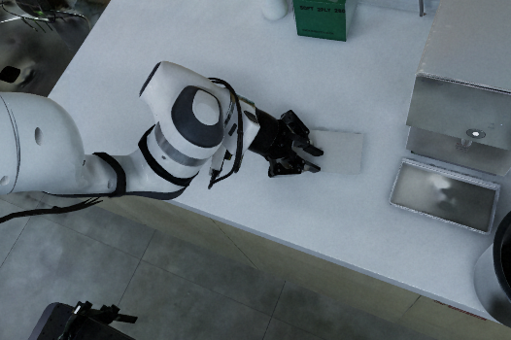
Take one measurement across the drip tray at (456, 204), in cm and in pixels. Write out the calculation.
Real size ≈ 9.2 cm
Edge pixels: (438, 219), (452, 172)
Apparent size = √((452 − 438)² + (219 − 172)²) = 49 px
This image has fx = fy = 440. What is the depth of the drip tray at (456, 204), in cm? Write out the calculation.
Distance from the camera = focal length × real size ÷ apparent size = 440 × 9.2 ÷ 49 = 82.6 cm
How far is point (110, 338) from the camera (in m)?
0.917
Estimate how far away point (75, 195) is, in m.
0.586
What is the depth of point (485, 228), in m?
0.768
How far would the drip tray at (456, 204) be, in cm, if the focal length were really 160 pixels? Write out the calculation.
Distance from the camera = focal length × real size ÷ apparent size = 160 × 9.2 ÷ 49 = 30.0 cm
